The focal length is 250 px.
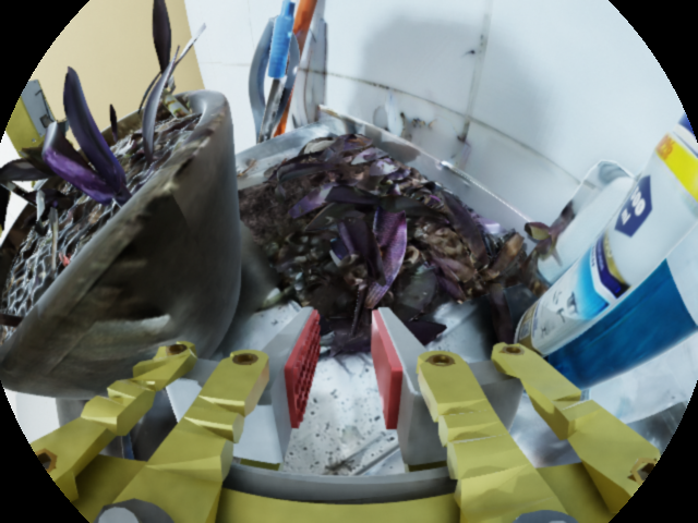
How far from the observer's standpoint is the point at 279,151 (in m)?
0.35

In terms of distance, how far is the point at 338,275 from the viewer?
18.7 centimetres

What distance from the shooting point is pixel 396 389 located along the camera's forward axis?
59 millimetres

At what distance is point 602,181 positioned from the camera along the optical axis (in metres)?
0.10

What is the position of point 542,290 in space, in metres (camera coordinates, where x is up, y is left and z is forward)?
(-0.028, -0.185, 0.192)

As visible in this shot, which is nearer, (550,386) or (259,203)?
(550,386)

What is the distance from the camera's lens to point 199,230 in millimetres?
98

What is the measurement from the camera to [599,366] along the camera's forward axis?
0.10 m

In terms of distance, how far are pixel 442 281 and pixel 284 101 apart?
35.0 centimetres

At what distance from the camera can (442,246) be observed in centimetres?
19.0

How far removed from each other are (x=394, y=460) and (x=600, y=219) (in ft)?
0.93

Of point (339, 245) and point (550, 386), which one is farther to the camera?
point (339, 245)

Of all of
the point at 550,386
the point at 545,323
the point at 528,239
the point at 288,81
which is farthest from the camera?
the point at 288,81

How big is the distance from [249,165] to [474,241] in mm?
318

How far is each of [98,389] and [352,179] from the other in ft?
0.86

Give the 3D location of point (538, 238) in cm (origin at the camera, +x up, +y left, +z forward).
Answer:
(2.0, -15.8, 17.1)

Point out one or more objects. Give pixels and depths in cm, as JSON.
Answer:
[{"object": "purple leaf", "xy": [394, 236], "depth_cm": 18.7}, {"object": "white cleaner bottle", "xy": [629, 250], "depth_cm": 6.9}, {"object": "purple plants", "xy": [95, 182], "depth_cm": 6.6}]

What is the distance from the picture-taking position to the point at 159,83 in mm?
68
